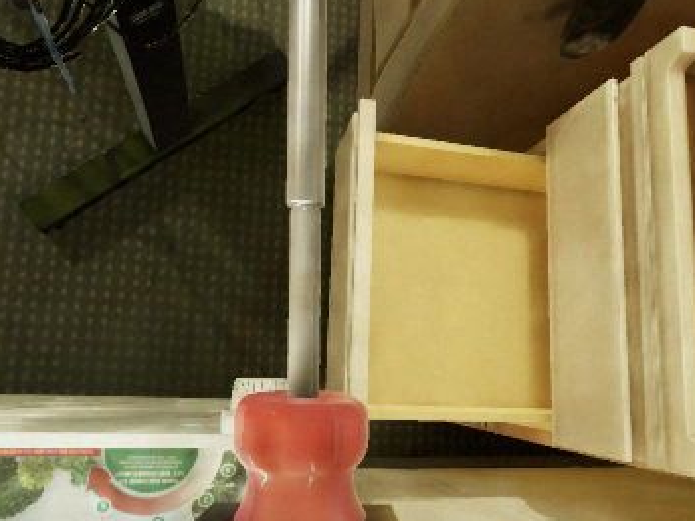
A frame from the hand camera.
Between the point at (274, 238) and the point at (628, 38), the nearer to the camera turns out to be the point at (628, 38).
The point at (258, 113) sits 1.113 meters from the camera.
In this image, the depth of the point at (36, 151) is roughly 0.985 meters.
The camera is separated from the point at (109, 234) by 0.983 meters.
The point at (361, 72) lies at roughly 1.041 meters from the camera.
